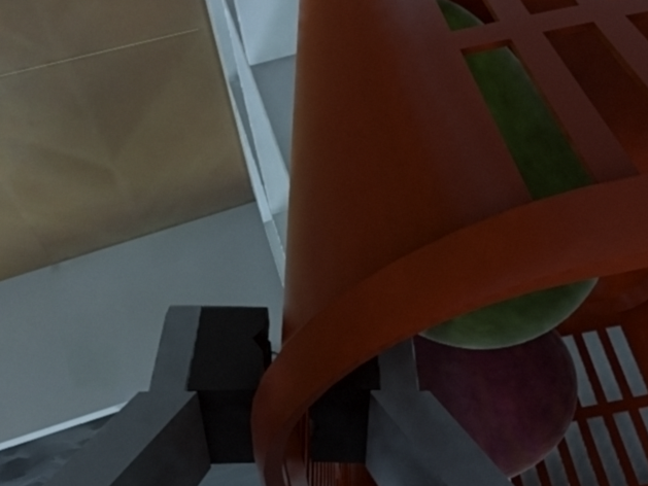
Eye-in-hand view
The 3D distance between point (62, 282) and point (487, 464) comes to 118 cm.
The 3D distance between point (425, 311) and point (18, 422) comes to 109 cm.
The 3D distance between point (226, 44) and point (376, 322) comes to 85 cm.
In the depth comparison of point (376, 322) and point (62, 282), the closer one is point (376, 322).
